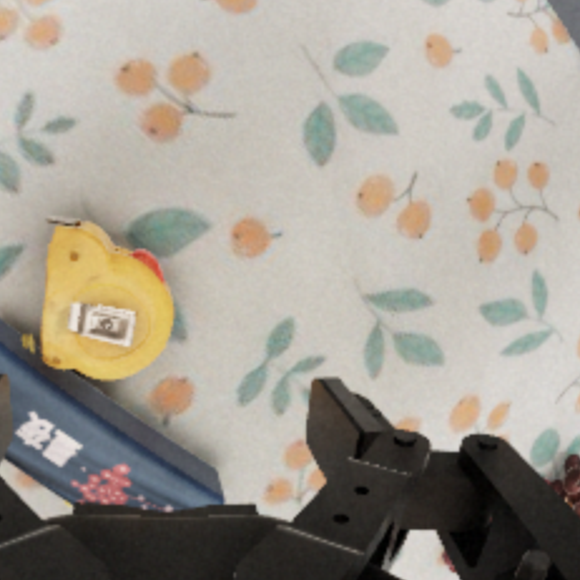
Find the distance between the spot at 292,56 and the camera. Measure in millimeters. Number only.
268

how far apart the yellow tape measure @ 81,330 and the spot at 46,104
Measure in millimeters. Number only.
121

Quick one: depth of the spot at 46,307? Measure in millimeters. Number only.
229

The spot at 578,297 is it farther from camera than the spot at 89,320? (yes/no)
Yes

